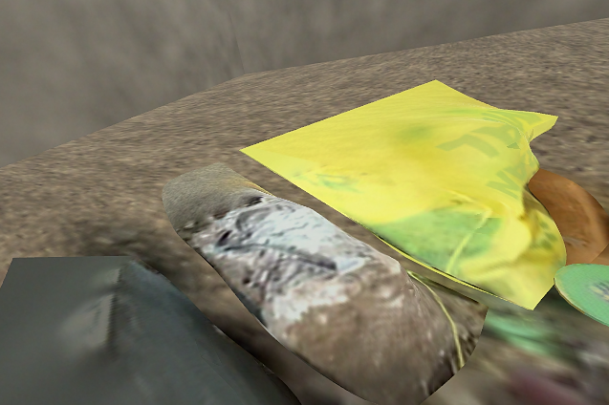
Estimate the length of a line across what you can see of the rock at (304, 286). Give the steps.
Actual span: about 52.3 cm
Edges: (164, 209), (458, 371)
Span in pixels = sqrt((458 - 164)^2 + (371 - 209)^2) = 336 px
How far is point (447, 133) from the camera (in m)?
0.440
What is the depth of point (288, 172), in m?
0.550
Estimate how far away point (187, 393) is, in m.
0.225
